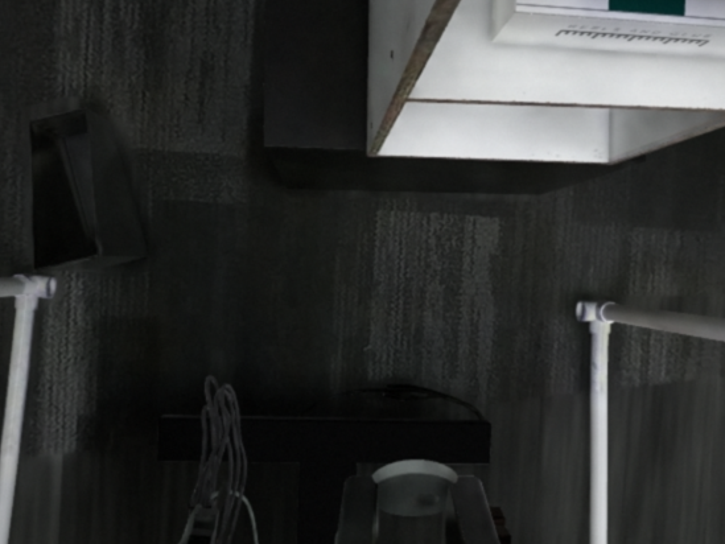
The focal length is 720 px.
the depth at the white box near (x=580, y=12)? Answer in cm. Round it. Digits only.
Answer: 50
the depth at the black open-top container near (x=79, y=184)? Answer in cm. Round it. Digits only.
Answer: 133
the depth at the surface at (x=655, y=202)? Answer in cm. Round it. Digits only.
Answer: 140
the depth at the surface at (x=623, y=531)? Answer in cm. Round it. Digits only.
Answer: 141
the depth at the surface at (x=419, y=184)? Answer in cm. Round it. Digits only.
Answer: 123
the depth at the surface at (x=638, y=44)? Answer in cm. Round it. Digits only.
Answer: 56
